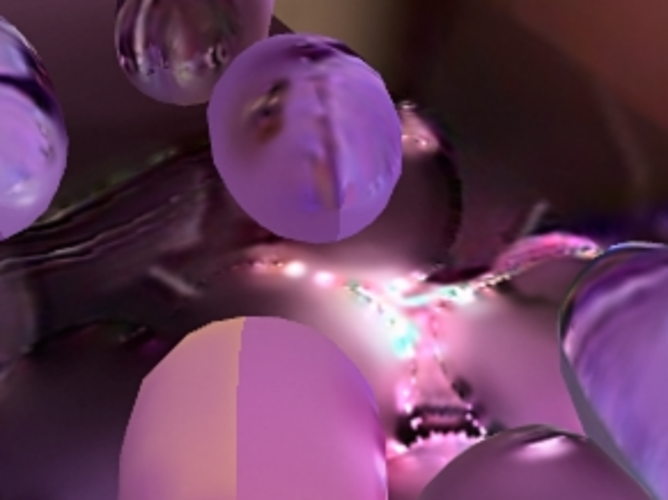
<question>Say the depth of point (x=648, y=102). (in centimetres) A rough figure will do.</question>
<answer>It's about 16 centimeters away.</answer>
<question>Estimate the distance between the camera and point (x=402, y=111). (in centimetres) A rough figure will do.</question>
<answer>Somewhere near 20 centimeters.</answer>
<question>Give an estimate of the distance between point (x=540, y=10) and point (x=533, y=97). (in centimetres) A rough figure will do.</question>
<answer>It comes to 2 centimeters.</answer>
<question>Tell me the distance between the camera and point (x=533, y=97). (in centimetres) A rough figure will do.</question>
<answer>Depth: 18 centimeters.</answer>
<question>Tell me the distance between the camera and point (x=547, y=283). (in centimetres) A rough figure will do.</question>
<answer>Roughly 17 centimeters.</answer>
<question>In this picture, how far from the camera is point (x=366, y=102) in centimetres? A rough figure will do.</question>
<answer>About 16 centimeters from the camera.</answer>
